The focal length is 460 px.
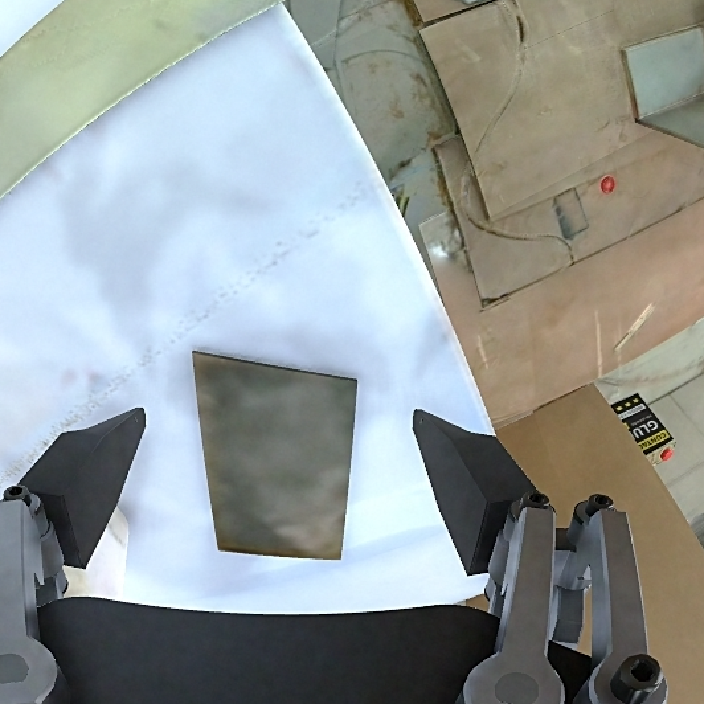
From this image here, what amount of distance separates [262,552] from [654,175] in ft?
3.97

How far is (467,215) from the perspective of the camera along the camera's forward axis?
0.94 m

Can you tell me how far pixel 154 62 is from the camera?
0.08m

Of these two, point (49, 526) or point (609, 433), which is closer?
point (49, 526)

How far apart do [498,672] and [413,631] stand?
0.01 meters

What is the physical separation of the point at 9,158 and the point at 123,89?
0.04 m

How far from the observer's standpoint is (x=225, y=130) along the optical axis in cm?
9.9

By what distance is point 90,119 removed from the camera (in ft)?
0.29

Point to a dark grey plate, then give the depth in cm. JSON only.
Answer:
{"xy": [286, 462], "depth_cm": 16.3}

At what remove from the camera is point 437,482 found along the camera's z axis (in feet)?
0.38

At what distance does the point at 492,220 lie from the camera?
95.2cm

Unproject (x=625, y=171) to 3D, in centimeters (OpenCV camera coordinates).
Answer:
(67.7, -41.0, 91.4)

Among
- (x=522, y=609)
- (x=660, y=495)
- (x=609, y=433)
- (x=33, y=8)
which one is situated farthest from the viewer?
(x=609, y=433)

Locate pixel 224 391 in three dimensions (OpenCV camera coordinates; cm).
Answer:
(-4.0, 1.3, 14.1)

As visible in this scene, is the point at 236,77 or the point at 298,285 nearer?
the point at 236,77

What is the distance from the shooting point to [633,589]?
1.88 inches

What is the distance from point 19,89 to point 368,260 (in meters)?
0.11

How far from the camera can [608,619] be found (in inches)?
1.74
